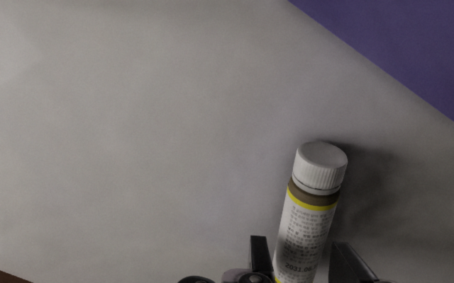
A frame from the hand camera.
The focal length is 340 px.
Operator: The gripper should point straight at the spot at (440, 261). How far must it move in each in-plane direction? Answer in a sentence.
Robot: The horizontal and vertical correction to target the spot at (440, 261) is 7.9 centimeters right and 1.1 centimeters down.
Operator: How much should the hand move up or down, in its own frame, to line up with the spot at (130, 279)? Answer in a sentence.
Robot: In gripper coordinates, the vertical delta from the gripper's pointing axis to the spot at (130, 279) is 3.4 centimeters down.
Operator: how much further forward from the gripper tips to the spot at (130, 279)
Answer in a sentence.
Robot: Along the tool axis, the spot at (130, 279) sits beyond the tool tip by 3.7 centimeters.
